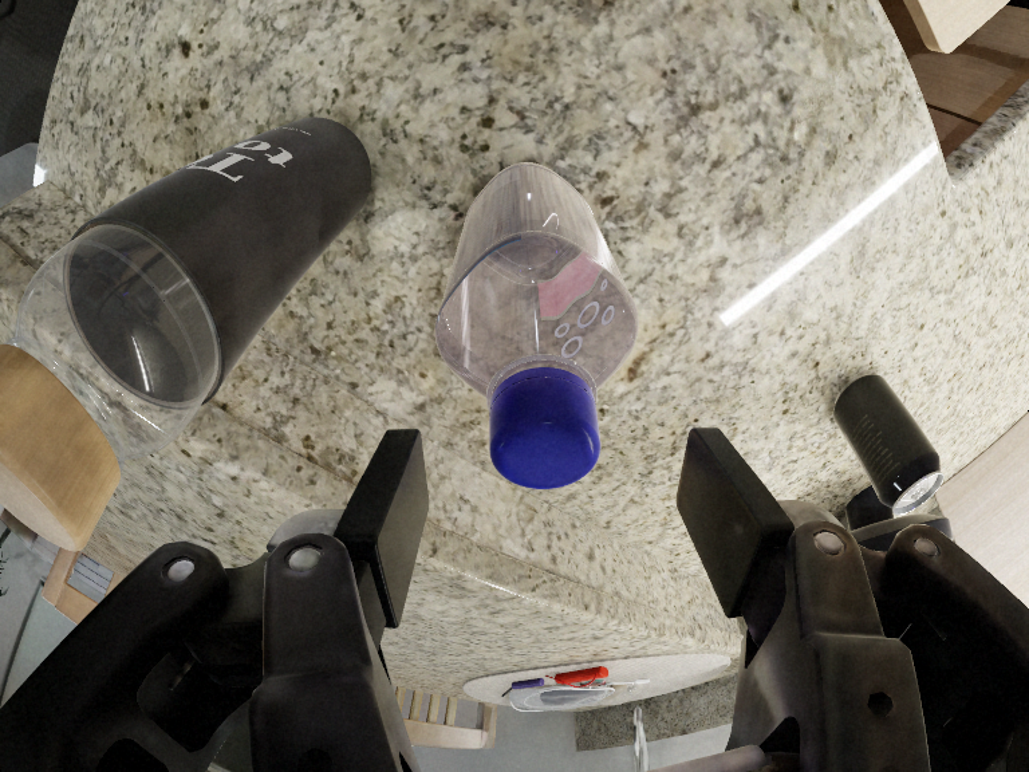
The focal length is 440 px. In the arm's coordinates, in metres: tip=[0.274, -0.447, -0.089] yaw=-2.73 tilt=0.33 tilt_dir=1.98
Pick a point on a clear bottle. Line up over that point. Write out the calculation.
Clear bottle: at (580, 304)
Going straight down, the gripper lands at: (551, 437)
Error right in the image: about 0.011 m
Error up in the image: about 0.012 m
Image right, in the arm's axes = (cos(yaw), sin(yaw)) = (cos(-2.73), sin(-2.73)) = (-0.916, -0.400)
Image up, in the arm's axes = (-sin(yaw), cos(yaw)) = (0.400, -0.916)
Move = error right * image right + error up * image up = 0.011 * (-0.916, -0.400) + 0.012 * (0.400, -0.916) = (-0.005, -0.015) m
New position = tip + move = (0.274, -0.447) + (-0.005, -0.015) = (0.269, -0.462) m
Length of the move = sqrt((-0.005)^2 + (-0.015)^2) = 0.016 m
Already lined up (within 0.02 m)? 0.016 < 0.02, so yes
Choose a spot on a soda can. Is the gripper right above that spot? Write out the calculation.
Soda can: at (891, 475)
Going straight down, the gripper lands at: (551, 437)
Error right in the image: about 0.287 m
Error up in the image: about -0.140 m
Image right, in the arm's axes = (cos(yaw), sin(yaw)) = (cos(-2.73), sin(-2.73)) = (-0.916, -0.400)
Image up, in the arm's axes = (-sin(yaw), cos(yaw)) = (0.400, -0.916)
Move = error right * image right + error up * image up = 0.287 * (-0.916, -0.400) + (-0.140) * (0.400, -0.916) = (-0.319, 0.013) m
New position = tip + move = (0.274, -0.447) + (-0.319, 0.013) = (-0.045, -0.434) m
Length of the move = sqrt((-0.319)^2 + 0.013^2) = 0.319 m
Lined up (within 0.02 m)? 0.319 >= 0.02, so no
